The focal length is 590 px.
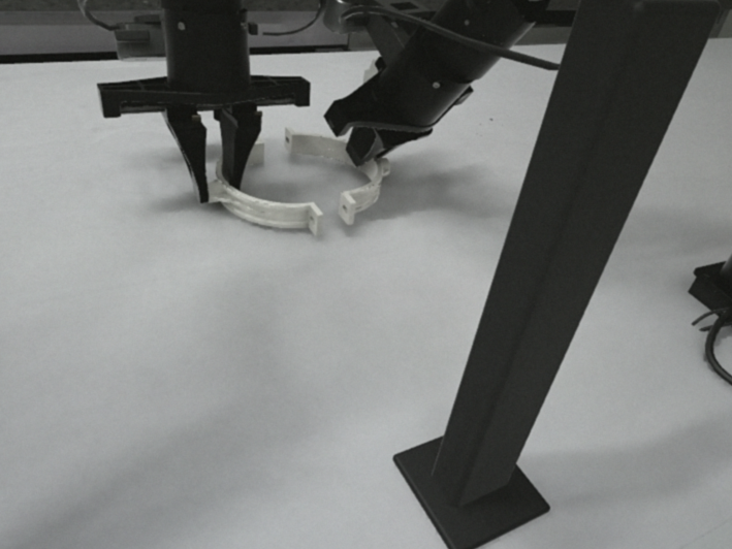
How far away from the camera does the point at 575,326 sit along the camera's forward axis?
0.779ft

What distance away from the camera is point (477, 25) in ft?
1.301

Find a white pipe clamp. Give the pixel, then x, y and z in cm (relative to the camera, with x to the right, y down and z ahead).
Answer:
(278, 214), at (-6.9, -4.7, 46.6)

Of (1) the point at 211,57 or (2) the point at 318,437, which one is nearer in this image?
(2) the point at 318,437

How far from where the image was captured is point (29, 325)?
362 millimetres

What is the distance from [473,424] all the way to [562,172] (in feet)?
0.405

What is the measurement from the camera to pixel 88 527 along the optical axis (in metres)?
0.268

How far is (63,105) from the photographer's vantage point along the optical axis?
60.7cm

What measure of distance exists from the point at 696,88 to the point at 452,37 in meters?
0.709

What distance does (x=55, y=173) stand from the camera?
1.647ft

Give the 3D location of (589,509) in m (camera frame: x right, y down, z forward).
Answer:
(0.115, 0.121, 0.306)

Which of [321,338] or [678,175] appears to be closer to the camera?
[321,338]

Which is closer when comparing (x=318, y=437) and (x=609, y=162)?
(x=609, y=162)

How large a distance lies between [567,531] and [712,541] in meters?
0.076

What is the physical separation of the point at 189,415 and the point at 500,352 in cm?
18.1

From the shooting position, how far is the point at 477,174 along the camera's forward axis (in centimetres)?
59.3

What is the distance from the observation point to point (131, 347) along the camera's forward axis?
0.358 metres

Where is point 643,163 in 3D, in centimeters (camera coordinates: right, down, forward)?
(9.0, -3.6, 19.2)
